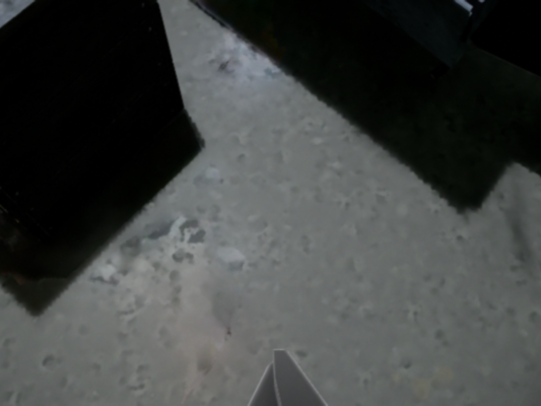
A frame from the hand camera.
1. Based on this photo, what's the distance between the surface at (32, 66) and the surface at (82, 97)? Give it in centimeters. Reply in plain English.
Going straight from the surface at (32, 66) to the surface at (82, 97) covers 9.4 centimeters.
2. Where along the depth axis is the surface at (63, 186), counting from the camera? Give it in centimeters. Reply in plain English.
The z-distance from the camera to the surface at (63, 186) is 71.8 centimeters.
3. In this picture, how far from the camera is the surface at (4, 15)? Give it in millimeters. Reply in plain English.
Looking through the camera, the surface at (4, 15) is about 497 millimeters away.
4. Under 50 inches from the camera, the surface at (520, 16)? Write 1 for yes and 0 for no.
1
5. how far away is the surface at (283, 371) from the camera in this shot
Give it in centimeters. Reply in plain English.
Relative to the camera, the surface at (283, 371) sits at a depth of 10.2 centimeters.
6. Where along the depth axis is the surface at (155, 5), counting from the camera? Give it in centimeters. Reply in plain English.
From the lens, the surface at (155, 5) is about 65.1 centimeters away.
